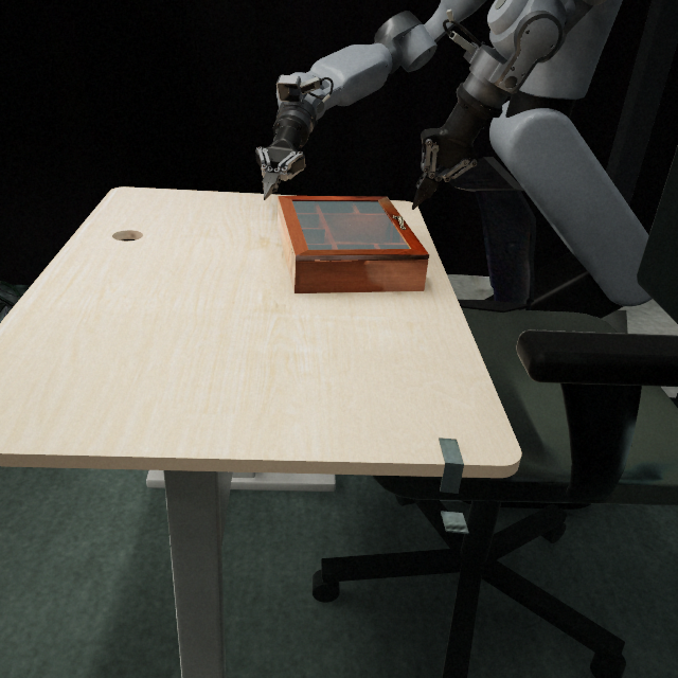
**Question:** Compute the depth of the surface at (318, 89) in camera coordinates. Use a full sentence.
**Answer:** The picture puts the surface at (318, 89) at a depth of 130.3 cm.

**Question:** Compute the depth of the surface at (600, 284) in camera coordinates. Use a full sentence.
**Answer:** The picture puts the surface at (600, 284) at a depth of 145.6 cm.

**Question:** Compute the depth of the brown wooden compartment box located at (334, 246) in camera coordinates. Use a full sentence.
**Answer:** The picture puts the brown wooden compartment box located at (334, 246) at a depth of 96.8 cm.

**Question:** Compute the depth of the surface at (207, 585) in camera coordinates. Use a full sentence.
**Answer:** The picture puts the surface at (207, 585) at a depth of 83.4 cm.

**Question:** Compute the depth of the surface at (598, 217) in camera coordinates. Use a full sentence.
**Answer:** The picture puts the surface at (598, 217) at a depth of 137.2 cm.

